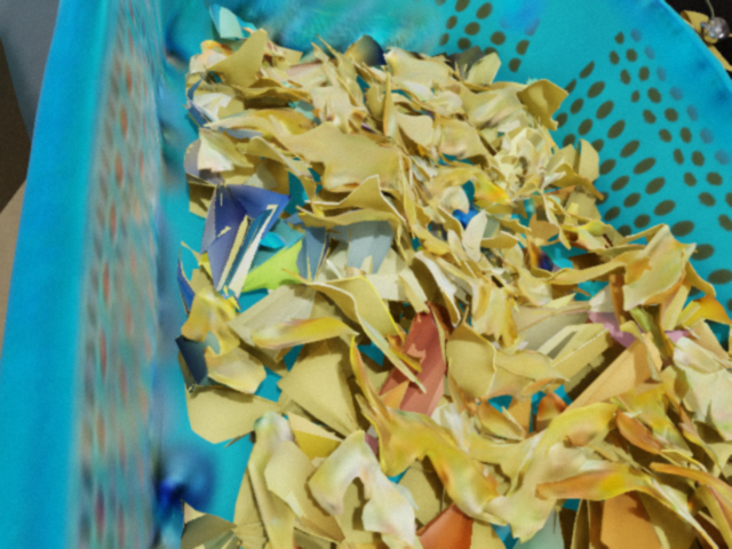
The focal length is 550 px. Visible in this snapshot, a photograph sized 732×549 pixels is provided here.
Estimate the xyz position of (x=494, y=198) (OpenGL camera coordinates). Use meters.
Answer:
(0.046, 0.027, -0.197)

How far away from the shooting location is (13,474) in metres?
0.063

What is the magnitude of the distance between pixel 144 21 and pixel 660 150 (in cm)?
18.1

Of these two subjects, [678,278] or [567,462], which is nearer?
[567,462]

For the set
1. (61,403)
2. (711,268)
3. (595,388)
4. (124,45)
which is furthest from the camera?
(711,268)

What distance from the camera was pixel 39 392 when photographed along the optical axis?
6.9 centimetres

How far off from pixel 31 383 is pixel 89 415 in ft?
0.040

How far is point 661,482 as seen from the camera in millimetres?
132

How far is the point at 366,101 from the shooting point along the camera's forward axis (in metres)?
0.206

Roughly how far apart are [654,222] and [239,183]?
150 mm

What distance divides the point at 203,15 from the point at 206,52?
2.4 cm

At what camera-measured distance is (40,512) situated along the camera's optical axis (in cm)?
6.2

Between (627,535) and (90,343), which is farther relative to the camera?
(627,535)

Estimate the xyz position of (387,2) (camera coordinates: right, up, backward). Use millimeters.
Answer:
(8, 108, -217)

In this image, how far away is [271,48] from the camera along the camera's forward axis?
202 mm

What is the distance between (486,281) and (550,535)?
69 mm

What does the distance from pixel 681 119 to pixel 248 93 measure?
15.5 cm

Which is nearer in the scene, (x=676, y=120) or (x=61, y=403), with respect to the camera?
(x=61, y=403)

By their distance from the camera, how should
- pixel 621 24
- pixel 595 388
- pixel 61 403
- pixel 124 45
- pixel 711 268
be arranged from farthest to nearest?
pixel 621 24
pixel 711 268
pixel 595 388
pixel 124 45
pixel 61 403

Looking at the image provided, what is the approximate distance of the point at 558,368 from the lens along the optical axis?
0.165 meters

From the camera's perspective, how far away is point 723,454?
0.145m

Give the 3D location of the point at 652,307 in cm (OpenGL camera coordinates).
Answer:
(8.8, -1.0, -16.9)

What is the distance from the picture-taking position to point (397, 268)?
6.35 inches
